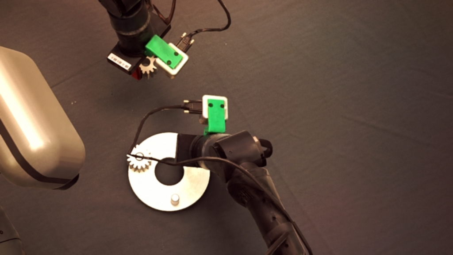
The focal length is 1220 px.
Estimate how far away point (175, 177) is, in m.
2.066
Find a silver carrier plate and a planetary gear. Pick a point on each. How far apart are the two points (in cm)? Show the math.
Silver carrier plate: at (147, 187), depth ≈ 204.9 cm
Planetary gear: at (144, 163), depth ≈ 203.6 cm
Gap across the image ≈ 4.1 cm
Depth gap = 204.9 - 203.6 = 1.3 cm
Total distance = √(gap across the image² + depth gap²) = √(4.1² + 1.3²) = 4.3 cm
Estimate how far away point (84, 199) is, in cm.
204.3
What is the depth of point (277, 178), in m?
2.078
